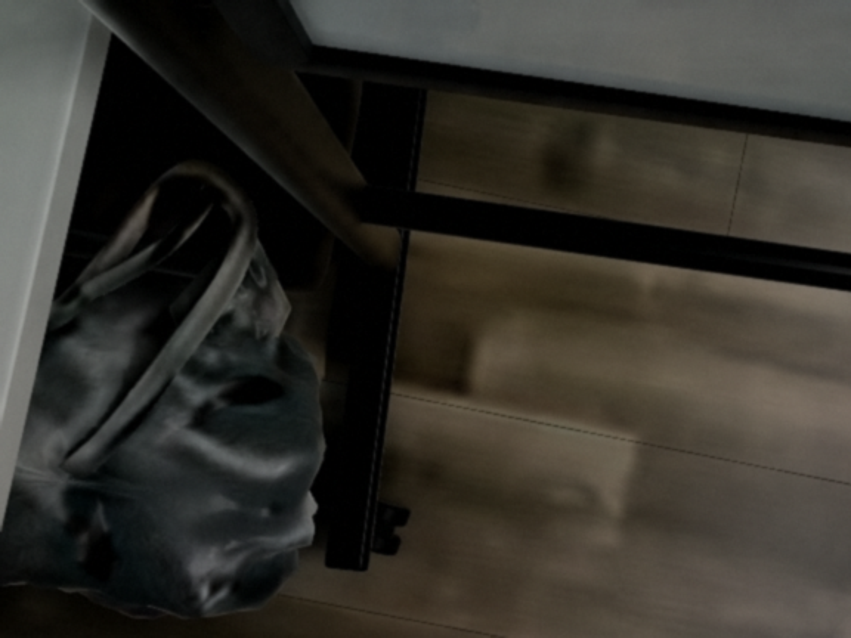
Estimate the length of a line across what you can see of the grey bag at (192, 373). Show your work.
Real size ≈ 31.1 cm
Endpoints: (138, 618), (235, 181)
Size in pixels = √((235 - 138)² + (618 - 181)²) = 448 px
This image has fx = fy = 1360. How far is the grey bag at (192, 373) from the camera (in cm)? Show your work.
Distance from the camera = focal length × real size / size in pixels = 1360 × 31.1 / 448 = 94.4 cm
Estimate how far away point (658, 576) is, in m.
1.254
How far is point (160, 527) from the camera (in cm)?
91.3
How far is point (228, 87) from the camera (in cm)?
44.9
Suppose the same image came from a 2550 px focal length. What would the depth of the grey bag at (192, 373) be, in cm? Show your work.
Distance from the camera = focal length × real size / size in pixels = 2550 × 31.1 / 448 = 177.0 cm
